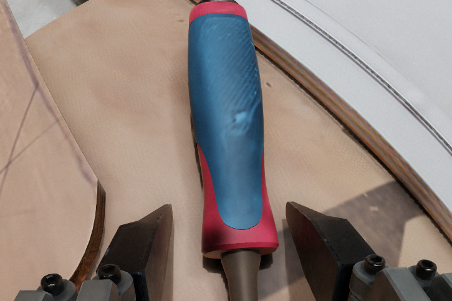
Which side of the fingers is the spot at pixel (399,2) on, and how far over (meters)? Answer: Roughly 0.145 meters to the right for the spot at pixel (399,2).
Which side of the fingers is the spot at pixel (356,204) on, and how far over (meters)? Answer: Roughly 0.062 meters to the right for the spot at pixel (356,204).
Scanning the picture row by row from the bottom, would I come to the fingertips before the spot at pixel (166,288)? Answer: No.
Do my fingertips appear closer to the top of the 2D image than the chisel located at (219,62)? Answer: No.
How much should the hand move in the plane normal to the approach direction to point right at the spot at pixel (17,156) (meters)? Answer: The sideways and vertical offset from the gripper's axis to the spot at pixel (17,156) is 0.098 meters to the left and 0.023 meters up.
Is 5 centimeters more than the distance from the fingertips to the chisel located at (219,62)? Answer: No.
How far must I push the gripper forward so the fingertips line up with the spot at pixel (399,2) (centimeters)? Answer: Roughly 12.4 centimeters.
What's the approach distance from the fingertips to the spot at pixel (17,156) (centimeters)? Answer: Something like 1.1 centimeters.
